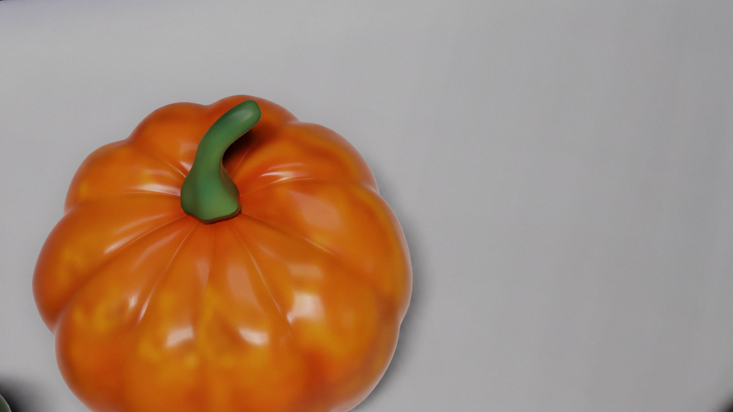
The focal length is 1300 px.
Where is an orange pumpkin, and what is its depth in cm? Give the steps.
Pixel: (270, 273)
Endpoints: (66, 385), (375, 179)
Apparent size = sqrt((375 - 66)**2 + (385 - 179)**2) = 371 px
Real size ~ 8.1 cm
Depth = focal length * real size / apparent size = 1300 * 8.1 / 371 = 28.4 cm
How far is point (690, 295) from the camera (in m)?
0.330
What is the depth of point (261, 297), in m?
0.272
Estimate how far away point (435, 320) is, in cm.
32.8
